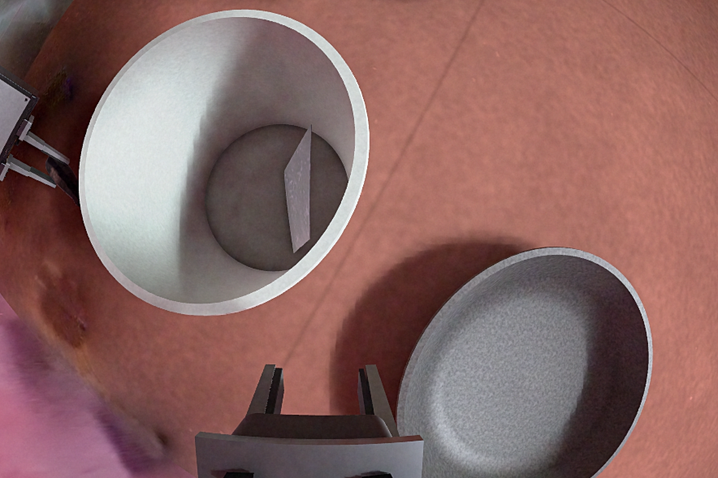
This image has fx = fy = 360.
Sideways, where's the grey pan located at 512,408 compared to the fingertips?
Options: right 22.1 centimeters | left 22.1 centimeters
right 22.1 centimeters
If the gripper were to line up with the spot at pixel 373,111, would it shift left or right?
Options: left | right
right
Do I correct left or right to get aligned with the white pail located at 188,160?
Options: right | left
left
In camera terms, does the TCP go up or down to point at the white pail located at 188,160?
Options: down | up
up
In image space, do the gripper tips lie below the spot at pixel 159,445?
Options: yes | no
no
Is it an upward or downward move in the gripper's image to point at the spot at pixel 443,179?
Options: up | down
up
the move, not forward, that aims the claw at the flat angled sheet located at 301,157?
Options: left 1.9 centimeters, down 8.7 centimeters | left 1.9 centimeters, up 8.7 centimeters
left 1.9 centimeters, up 8.7 centimeters
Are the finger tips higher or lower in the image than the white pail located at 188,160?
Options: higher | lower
lower
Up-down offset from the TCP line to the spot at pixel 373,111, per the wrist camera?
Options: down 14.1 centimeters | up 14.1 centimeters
up 14.1 centimeters
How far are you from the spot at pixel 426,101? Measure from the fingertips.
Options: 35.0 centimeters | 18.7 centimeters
35.0 centimeters
